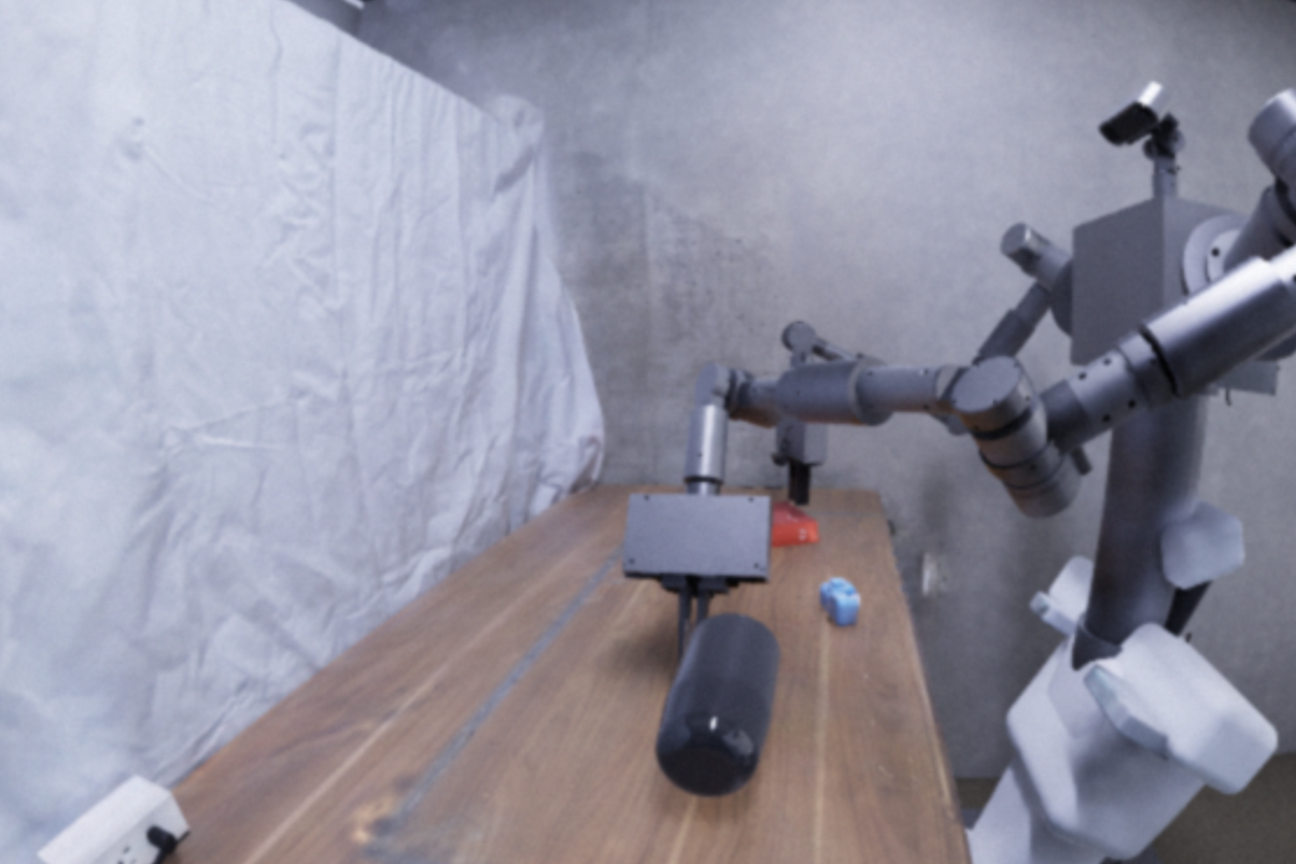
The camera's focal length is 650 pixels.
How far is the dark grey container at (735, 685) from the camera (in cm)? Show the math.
True span ≈ 8.8 cm
Edge pixels: (669, 691), (771, 720)
Apparent span = √((771 - 669)² + (720 - 691)²) = 106 px
Depth = focal length · true span / apparent span = 650 · 8.8 / 106 = 54.0 cm
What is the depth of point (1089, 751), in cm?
77.2
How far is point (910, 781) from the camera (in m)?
0.54
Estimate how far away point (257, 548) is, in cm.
59.5
